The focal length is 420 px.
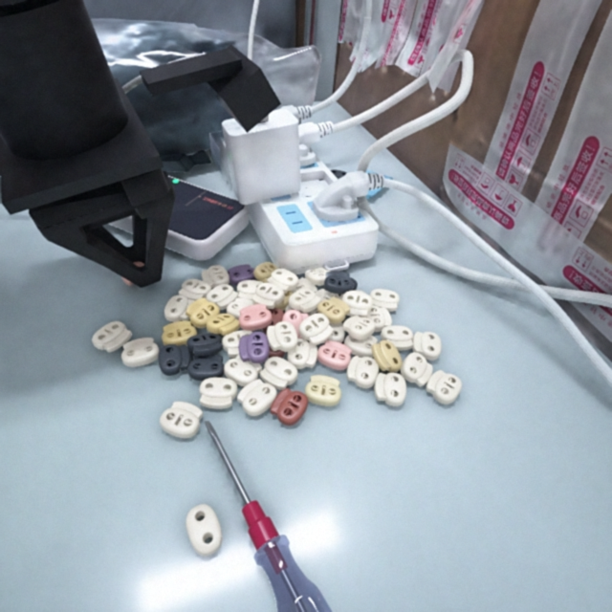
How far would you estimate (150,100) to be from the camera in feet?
1.10

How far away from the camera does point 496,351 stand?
26.1cm

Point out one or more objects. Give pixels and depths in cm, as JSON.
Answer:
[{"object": "white cord lock", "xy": [280, 373], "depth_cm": 22.9}, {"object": "white cables", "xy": [443, 112], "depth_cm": 26.0}, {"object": "white charger block", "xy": [257, 175], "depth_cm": 29.5}]

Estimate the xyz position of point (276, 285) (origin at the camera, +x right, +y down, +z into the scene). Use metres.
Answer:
(-0.019, -0.013, 0.272)

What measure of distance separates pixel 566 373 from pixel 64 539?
27.4 centimetres

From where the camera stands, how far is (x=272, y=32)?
0.52 m

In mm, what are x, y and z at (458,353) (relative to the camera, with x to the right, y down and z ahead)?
(94, 29, 258)

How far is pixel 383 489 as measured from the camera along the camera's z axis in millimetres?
196

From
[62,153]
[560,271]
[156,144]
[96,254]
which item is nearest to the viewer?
[62,153]

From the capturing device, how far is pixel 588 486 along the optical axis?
204 mm

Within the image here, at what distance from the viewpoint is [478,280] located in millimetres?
298

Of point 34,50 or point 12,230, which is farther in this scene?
point 12,230

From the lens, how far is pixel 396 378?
0.24 m

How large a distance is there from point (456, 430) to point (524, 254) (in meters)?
0.15

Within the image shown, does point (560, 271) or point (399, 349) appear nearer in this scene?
point (399, 349)

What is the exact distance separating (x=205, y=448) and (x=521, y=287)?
227mm

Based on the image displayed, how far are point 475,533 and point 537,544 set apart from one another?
0.088 feet

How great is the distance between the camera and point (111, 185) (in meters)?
0.21
